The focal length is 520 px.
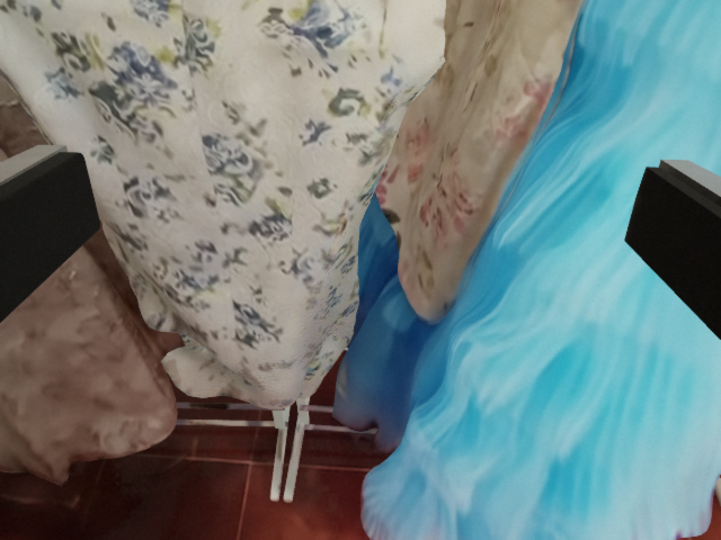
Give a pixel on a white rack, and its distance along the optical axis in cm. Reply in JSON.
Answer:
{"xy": [282, 414], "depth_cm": 143.0}

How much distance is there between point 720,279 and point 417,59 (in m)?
0.42

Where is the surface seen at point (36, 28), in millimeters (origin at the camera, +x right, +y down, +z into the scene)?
(-269, -200, 434)

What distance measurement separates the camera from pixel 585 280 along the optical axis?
1.363 feet

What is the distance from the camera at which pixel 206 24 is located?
0.42 metres

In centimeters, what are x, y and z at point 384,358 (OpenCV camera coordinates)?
(4.4, 15.9, 94.4)

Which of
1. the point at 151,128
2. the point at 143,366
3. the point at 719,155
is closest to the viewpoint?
the point at 719,155

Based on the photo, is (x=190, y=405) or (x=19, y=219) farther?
(x=190, y=405)

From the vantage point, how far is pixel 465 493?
610mm

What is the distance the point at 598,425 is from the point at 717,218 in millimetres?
490

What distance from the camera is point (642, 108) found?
1.222 ft

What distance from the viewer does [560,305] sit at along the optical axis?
437 mm

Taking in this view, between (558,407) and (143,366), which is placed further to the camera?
(143,366)

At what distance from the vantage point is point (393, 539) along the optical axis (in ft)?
2.78

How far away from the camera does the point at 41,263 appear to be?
0.07 metres

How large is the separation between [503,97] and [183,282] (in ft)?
1.49

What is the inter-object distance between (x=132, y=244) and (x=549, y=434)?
51.0cm

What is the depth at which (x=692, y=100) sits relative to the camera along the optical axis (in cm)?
35.7
